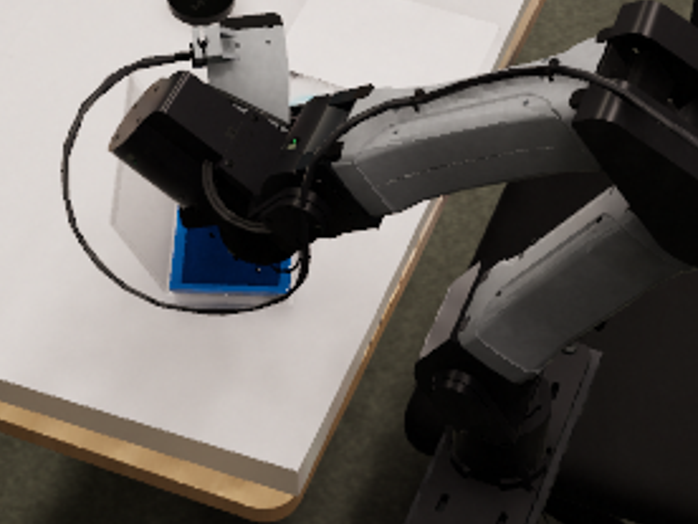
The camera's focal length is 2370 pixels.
<question>the camera and the point at column 84, row 201 more than 0.86 m apart?</question>
<answer>yes</answer>
<question>In three-dimensional space, how far apart are the point at column 193, row 396 and the black cap at pixel column 206, row 1? A rough figure will do.</question>
<answer>approximately 0.4 m</answer>
<question>For this image, determine the depth of the point at column 193, row 396. A rough figure will do.</question>
<answer>approximately 1.6 m</answer>
